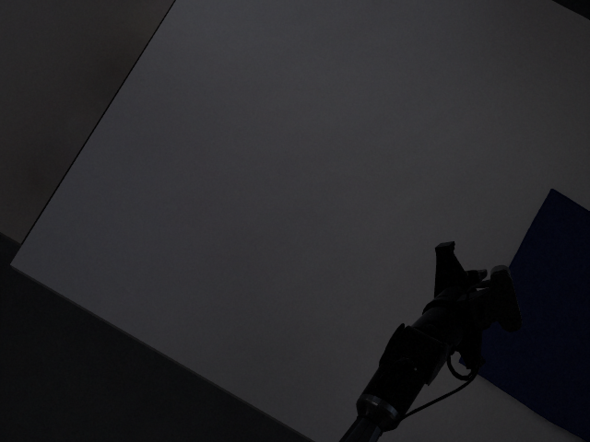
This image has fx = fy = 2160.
depth at point x=173, y=93 (m) ... 3.14
depth at point x=294, y=413 (m) ... 2.99
point x=85, y=429 vs point x=480, y=281 nearer ... point x=480, y=281
point x=107, y=273 / point x=294, y=413 distance (m) ... 0.34
range to point x=107, y=273 (m) ... 3.07
distance camera to point x=450, y=209 (m) ... 3.06
